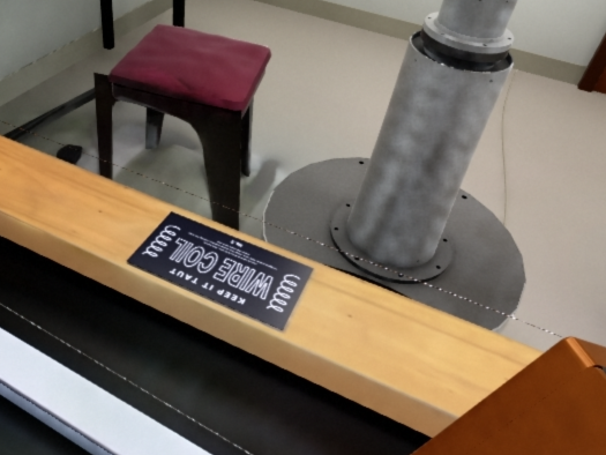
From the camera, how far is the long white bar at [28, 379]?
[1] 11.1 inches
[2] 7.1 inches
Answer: [1]
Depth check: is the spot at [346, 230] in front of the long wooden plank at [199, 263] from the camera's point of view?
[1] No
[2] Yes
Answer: [1]
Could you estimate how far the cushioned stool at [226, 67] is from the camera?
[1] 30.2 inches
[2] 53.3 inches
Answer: [2]
